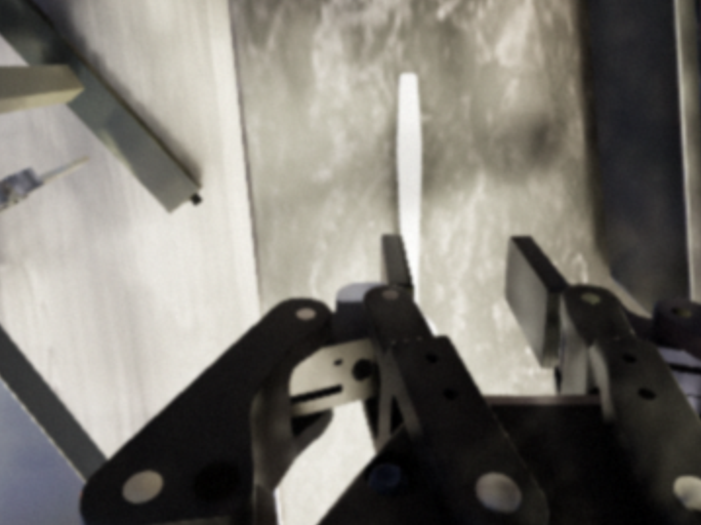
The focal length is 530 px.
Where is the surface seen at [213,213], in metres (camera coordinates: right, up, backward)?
(-0.277, 0.119, -1.098)

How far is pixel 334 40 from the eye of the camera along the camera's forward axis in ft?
0.678

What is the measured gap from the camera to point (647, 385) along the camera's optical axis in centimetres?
9.0

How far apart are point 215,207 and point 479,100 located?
36.76 inches

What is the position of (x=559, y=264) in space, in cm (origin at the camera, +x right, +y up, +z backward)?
(10.1, 0.3, -25.7)

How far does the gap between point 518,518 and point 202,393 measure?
0.053 metres

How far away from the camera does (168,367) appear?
47.93 inches

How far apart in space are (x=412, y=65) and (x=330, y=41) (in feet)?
0.121

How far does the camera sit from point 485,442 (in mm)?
80

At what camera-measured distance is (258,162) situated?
0.224 m

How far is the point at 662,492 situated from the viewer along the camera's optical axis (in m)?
0.073

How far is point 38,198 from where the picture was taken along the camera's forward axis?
3.450 ft

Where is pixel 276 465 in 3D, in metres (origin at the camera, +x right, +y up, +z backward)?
(-0.013, -0.035, -0.112)

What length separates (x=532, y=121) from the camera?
0.229m

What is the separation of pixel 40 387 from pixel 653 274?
334 millimetres

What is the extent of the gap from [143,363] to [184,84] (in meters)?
0.595

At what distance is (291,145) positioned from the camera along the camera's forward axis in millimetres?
222
